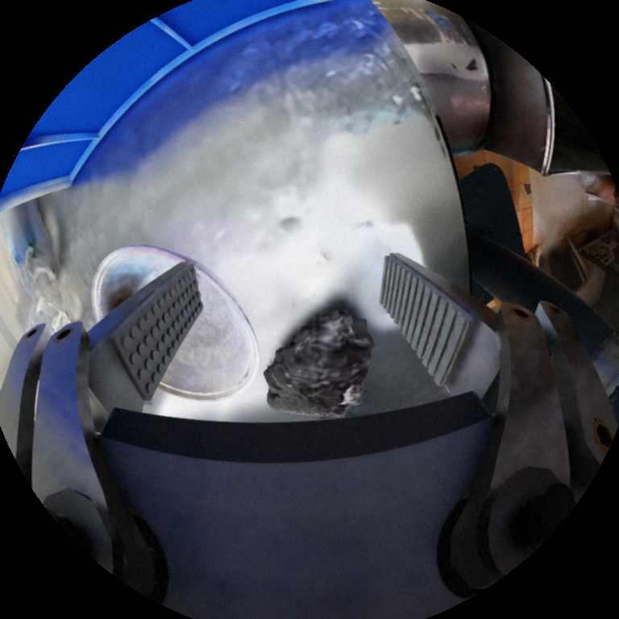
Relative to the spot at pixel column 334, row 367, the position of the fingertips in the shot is higher.
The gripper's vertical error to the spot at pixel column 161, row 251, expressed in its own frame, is 0.8 cm up.
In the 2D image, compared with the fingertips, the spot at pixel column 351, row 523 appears lower.
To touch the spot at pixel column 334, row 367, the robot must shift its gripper 3.5 cm to the right, 10.8 cm down and 5.2 cm forward.
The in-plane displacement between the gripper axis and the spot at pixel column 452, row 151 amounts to 23.9 cm to the right and 13.0 cm up.
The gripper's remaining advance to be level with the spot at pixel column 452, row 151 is 20.2 cm.
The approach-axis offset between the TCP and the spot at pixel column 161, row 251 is 4.0 cm.
